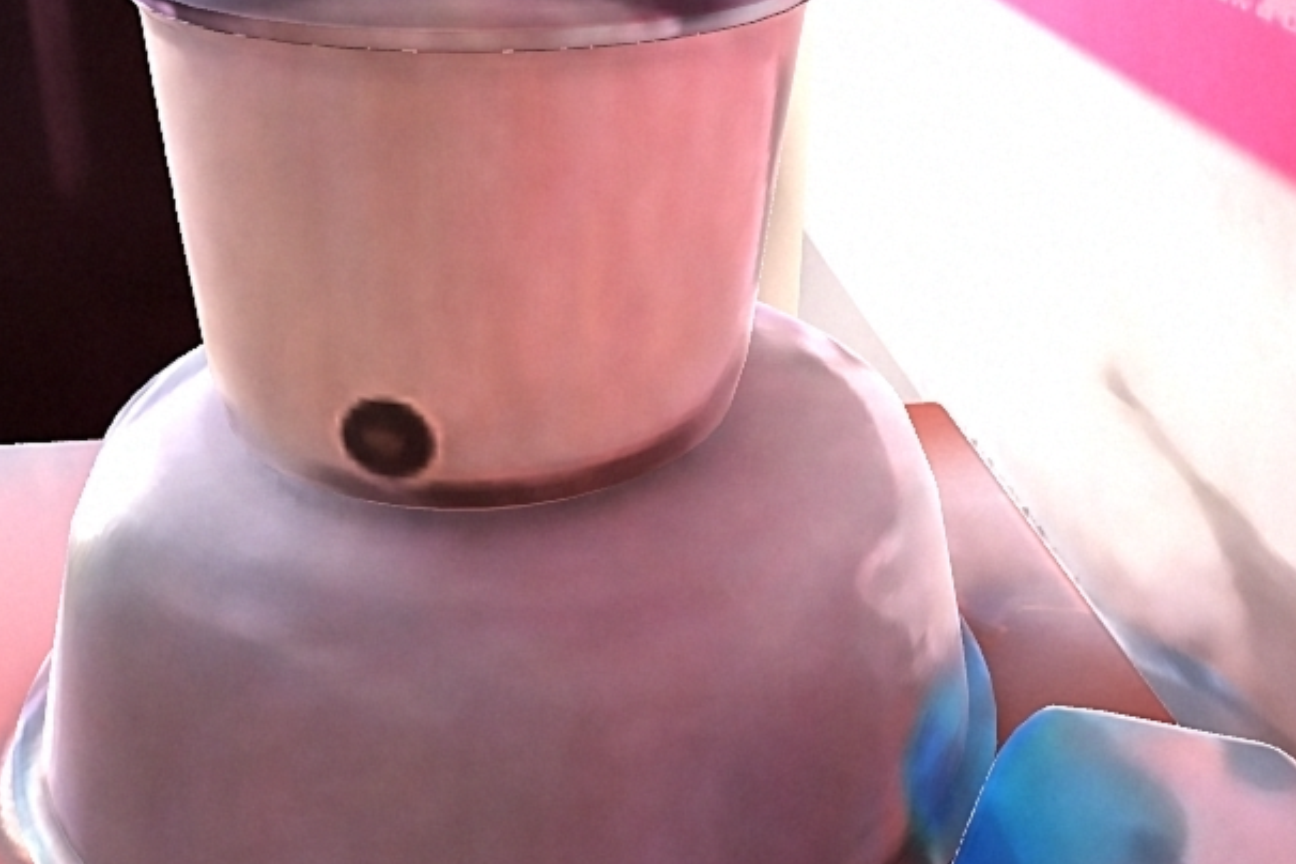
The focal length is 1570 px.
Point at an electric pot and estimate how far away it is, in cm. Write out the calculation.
Position in the image: (373, 347)
Endpoints: (183, 246), (765, 243)
Apparent size = √((765 − 183)² + (246 − 243)²) = 582 px
Physical size ≈ 15.1 cm
Distance from the camera = focal length × physical size ÷ apparent size = 1570 × 15.1 ÷ 582 = 40.7 cm
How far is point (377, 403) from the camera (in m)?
0.387
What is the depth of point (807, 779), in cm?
39.8
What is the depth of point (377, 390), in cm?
38.6
